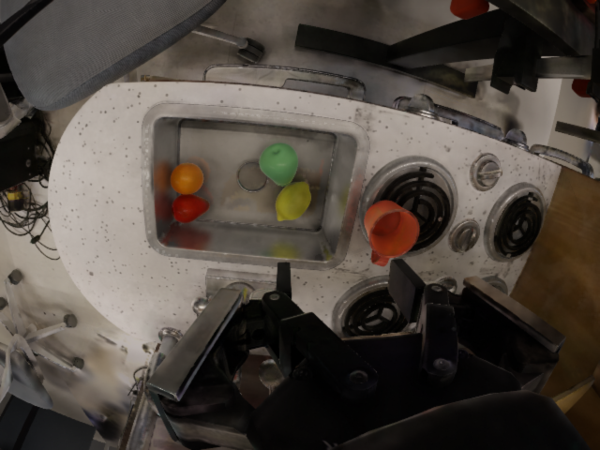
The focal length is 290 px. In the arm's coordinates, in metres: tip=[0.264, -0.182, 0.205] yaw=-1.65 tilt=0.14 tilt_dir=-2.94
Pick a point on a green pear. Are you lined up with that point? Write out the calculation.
Green pear: pixel (275, 157)
Where the gripper would land: (303, 169)
Offset right in the image ≈ -0.037 m
Offset up in the image ≈ 0.025 m
Image right, in the arm's axes = (cos(yaw), sin(yaw)) = (cos(-1.65), sin(-1.65)) = (-0.079, -0.997)
Image up, in the arm's axes = (-sin(yaw), cos(yaw)) = (0.997, -0.079)
Move = offset right * image right + offset up * image up = -0.037 * (-0.079, -0.997) + 0.025 * (0.997, -0.079) = (0.028, 0.035) m
New position = tip + move = (0.264, -0.182) + (0.028, 0.035) = (0.292, -0.147) m
Distance to move = sqrt(0.028^2 + 0.035^2) = 0.045 m
Lined up (within 0.02 m)? 0.045 >= 0.02, so no
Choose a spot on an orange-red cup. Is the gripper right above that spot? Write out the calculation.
Orange-red cup: pixel (397, 227)
Where the gripper would land: (303, 169)
Offset right in the image ≈ 0.103 m
Offset up in the image ≈ -0.046 m
Image right, in the arm's axes = (cos(yaw), sin(yaw)) = (cos(-1.65), sin(-1.65)) = (-0.079, -0.997)
Image up, in the arm's axes = (-sin(yaw), cos(yaw)) = (0.997, -0.079)
Move = offset right * image right + offset up * image up = 0.103 * (-0.079, -0.997) + (-0.046) * (0.997, -0.079) = (-0.054, -0.099) m
New position = tip + move = (0.264, -0.182) + (-0.054, -0.099) = (0.210, -0.281) m
Distance to move = sqrt((-0.054)^2 + (-0.099)^2) = 0.113 m
Lined up (within 0.02 m)? 0.113 >= 0.02, so no
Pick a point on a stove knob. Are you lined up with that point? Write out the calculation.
Stove knob: pixel (469, 238)
Where the gripper would land: (303, 169)
Offset right in the image ≈ 0.222 m
Offset up in the image ≈ -0.071 m
Image right, in the arm's axes = (cos(yaw), sin(yaw)) = (cos(-1.65), sin(-1.65)) = (-0.079, -0.997)
Image up, in the arm's axes = (-sin(yaw), cos(yaw)) = (0.997, -0.079)
Move = offset right * image right + offset up * image up = 0.222 * (-0.079, -0.997) + (-0.071) * (0.997, -0.079) = (-0.088, -0.216) m
New position = tip + move = (0.264, -0.182) + (-0.088, -0.216) = (0.176, -0.398) m
Distance to move = sqrt((-0.088)^2 + (-0.216)^2) = 0.233 m
Lined up (within 0.02 m)? 0.233 >= 0.02, so no
